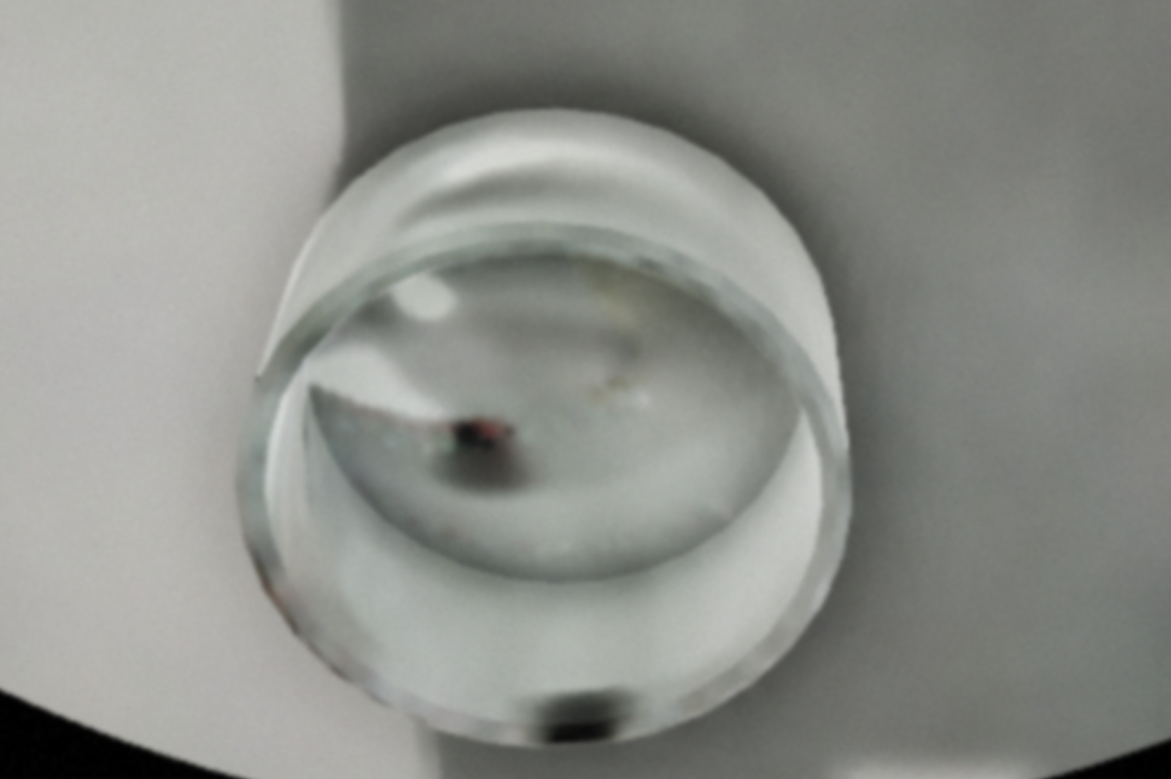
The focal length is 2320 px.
In reality, the small round container is 3.0 centimetres wide.
Measured from the camera, the small round container is 13.0 centimetres away.
